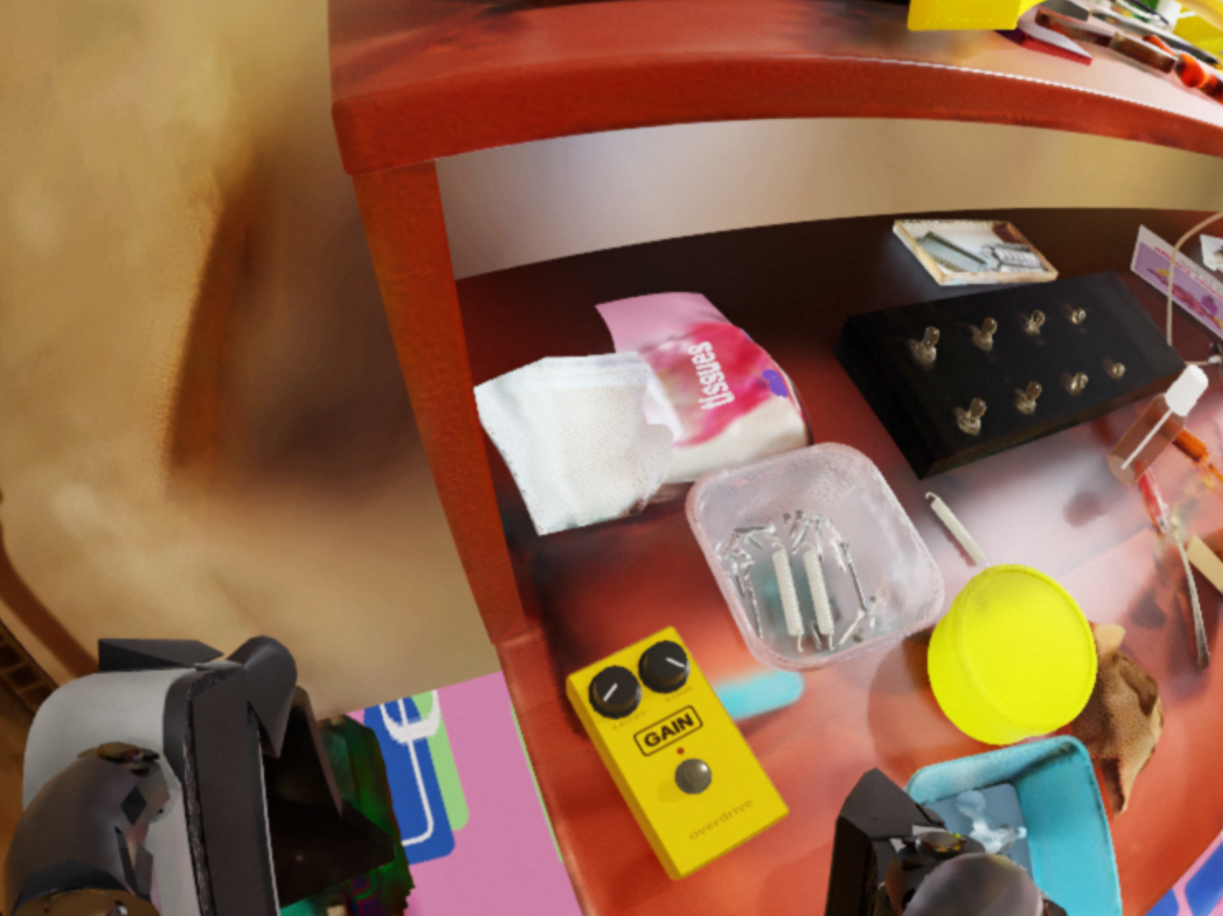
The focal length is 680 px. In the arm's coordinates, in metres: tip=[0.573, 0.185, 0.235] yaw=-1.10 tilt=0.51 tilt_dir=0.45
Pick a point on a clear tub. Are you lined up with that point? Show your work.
Clear tub: pixel (824, 482)
Spot straight below the gripper: (574, 874)
Error right in the image ≈ 0.143 m
Error up in the image ≈ 0.204 m
Image right, in the arm's axes = (cos(yaw), sin(yaw)) = (cos(-1.10), sin(-1.10)) = (0.454, -0.891)
Image up, in the arm's axes = (-sin(yaw), cos(yaw)) = (0.891, 0.454)
Move = error right * image right + error up * image up = 0.143 * (0.454, -0.891) + 0.204 * (0.891, 0.454) = (0.247, -0.035) m
Target = tip + move = (0.573, 0.185) + (0.247, -0.035) = (0.820, 0.150) m
Distance to move = sqrt(0.247^2 + (-0.035)^2) = 0.249 m
Lined up (within 0.02 m)? 0.249 >= 0.02, so no
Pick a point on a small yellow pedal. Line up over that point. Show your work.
Small yellow pedal: pixel (636, 690)
Spot straight below the gripper: (574, 874)
Error right in the image ≈ 0.027 m
Error up in the image ≈ 0.078 m
Image right, in the arm's axes = (cos(yaw), sin(yaw)) = (cos(-1.10), sin(-1.10)) = (0.454, -0.891)
Image up, in the arm's axes = (-sin(yaw), cos(yaw)) = (0.891, 0.454)
Move = error right * image right + error up * image up = 0.027 * (0.454, -0.891) + 0.078 * (0.891, 0.454) = (0.082, 0.011) m
Target = tip + move = (0.573, 0.185) + (0.082, 0.011) = (0.655, 0.196) m
Distance to move = sqrt(0.082^2 + 0.011^2) = 0.083 m
Lined up before the move (within 0.02 m)? 0.083 >= 0.02, so no
